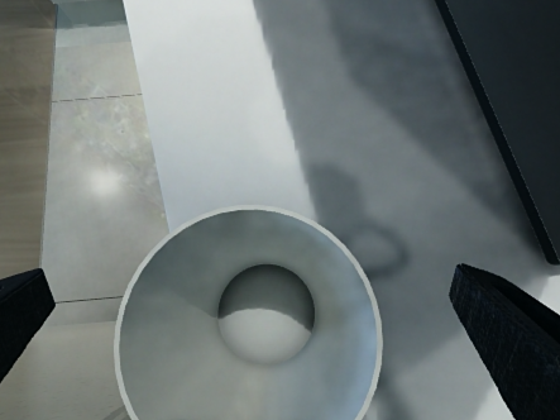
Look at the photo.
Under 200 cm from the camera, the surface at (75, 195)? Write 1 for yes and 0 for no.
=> 1
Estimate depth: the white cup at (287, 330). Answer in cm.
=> 18.0
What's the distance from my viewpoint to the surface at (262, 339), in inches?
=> 7.0
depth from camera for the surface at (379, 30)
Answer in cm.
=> 22.5
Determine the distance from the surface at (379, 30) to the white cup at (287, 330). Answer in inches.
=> 7.7
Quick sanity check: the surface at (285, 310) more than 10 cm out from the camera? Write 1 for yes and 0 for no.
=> 1
